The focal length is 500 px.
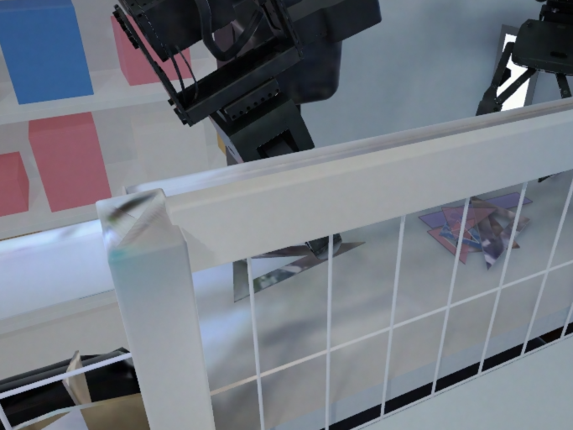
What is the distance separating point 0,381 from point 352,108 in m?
1.615

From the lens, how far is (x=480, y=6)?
50.83 inches

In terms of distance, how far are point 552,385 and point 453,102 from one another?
1.211 metres

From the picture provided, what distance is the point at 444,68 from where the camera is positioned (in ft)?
4.841

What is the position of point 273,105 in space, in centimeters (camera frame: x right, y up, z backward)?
(-1.0, 8.1, -36.8)

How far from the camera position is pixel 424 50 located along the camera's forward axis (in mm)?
1538

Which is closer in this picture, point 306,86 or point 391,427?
point 391,427

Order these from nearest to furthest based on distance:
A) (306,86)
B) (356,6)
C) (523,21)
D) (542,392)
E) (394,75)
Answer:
(356,6) → (542,392) → (306,86) → (523,21) → (394,75)

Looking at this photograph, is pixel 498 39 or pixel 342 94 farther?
pixel 342 94

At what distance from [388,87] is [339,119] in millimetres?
430

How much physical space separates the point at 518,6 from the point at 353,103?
2.933ft

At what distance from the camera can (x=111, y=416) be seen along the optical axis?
291 millimetres

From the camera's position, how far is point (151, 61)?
12.88 inches

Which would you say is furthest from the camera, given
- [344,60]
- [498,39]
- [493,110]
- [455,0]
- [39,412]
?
[344,60]

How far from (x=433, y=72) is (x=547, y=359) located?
126.4 centimetres

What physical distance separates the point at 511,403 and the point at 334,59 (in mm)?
712

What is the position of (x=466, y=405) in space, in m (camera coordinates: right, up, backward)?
(0.139, -0.147, -0.384)

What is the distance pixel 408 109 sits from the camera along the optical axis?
169.0 centimetres

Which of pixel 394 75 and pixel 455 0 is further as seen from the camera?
pixel 394 75

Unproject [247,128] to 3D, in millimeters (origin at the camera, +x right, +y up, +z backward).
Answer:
(-28, 62, -361)

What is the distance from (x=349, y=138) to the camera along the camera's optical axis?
2.129 m

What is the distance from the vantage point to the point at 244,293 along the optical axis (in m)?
0.435

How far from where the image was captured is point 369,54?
183.2cm
